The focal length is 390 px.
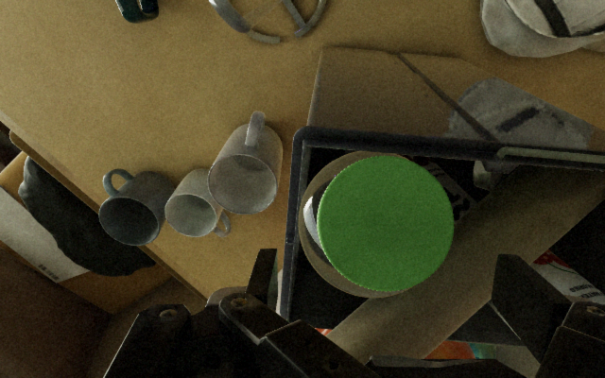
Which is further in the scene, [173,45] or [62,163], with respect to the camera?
[62,163]

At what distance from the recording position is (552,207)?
0.240 metres

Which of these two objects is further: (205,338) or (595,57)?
(595,57)

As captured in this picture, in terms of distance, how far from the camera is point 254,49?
1.719ft

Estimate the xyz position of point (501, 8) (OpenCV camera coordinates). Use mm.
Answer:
(232, -211, 456)

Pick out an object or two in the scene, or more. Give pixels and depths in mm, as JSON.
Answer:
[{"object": "tall white mug", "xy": [243, 192], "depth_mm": 551}, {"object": "gray blue mug", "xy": [152, 190], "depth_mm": 580}, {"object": "green lidded container", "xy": [373, 235], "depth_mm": 168}, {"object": "small white mug", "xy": [192, 220], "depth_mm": 609}, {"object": "metal paper towel holder", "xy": [265, 8], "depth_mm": 300}]

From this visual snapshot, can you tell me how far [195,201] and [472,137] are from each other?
19.34 inches

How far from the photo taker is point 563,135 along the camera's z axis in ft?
0.820

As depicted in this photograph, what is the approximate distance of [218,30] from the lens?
514 millimetres

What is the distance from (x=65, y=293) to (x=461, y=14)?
1285 mm

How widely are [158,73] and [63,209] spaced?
0.596 metres

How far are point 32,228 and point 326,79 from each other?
3.461 ft

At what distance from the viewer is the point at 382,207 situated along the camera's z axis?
16.9cm

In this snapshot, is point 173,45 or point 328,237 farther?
point 173,45

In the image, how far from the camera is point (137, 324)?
0.328ft

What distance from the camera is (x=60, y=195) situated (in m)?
0.942

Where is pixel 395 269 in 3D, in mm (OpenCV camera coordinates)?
(40, 34, 167)

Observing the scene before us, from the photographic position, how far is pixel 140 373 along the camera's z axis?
3.28 inches
